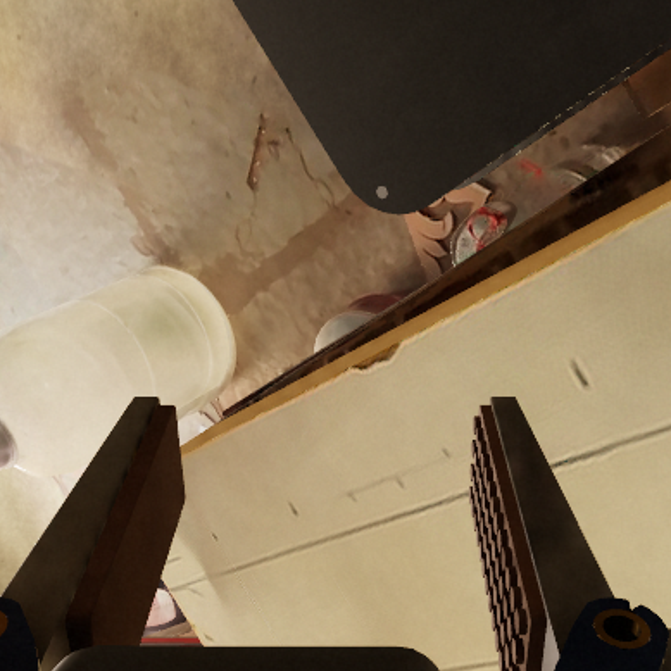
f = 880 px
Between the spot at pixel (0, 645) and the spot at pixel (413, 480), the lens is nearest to the spot at pixel (0, 645).
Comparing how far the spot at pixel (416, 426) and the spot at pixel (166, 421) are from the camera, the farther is the spot at pixel (416, 426).
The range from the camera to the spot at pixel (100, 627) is 10.9 centimetres.
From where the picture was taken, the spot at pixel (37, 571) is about 11.2 centimetres away.
